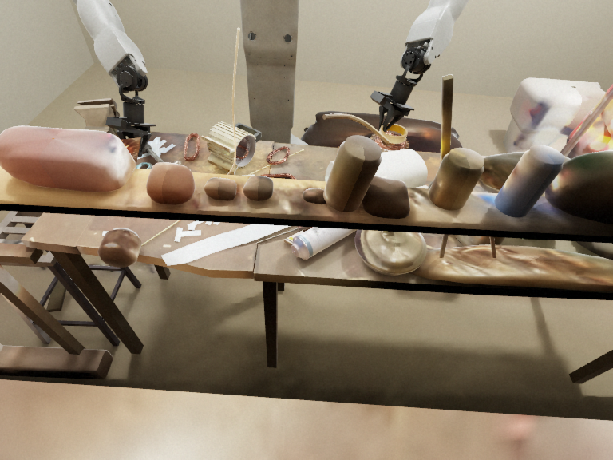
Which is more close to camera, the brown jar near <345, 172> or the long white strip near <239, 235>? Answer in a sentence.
Between the long white strip near <239, 235> and the brown jar near <345, 172>, the nearer to the camera turns out to be the brown jar.
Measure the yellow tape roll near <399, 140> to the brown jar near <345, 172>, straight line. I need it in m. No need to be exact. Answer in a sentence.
The direct distance between the yellow tape roll near <399, 140> and the brown jar near <345, 172> works out to 0.52m.
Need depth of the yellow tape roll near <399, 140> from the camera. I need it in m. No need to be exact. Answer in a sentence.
The estimated depth of the yellow tape roll near <399, 140> from the camera is 1.06m.
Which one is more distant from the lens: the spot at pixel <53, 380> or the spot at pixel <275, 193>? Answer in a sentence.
Measured from the camera, the farther of the spot at pixel <53, 380> and the spot at pixel <275, 193> is the spot at pixel <53, 380>.
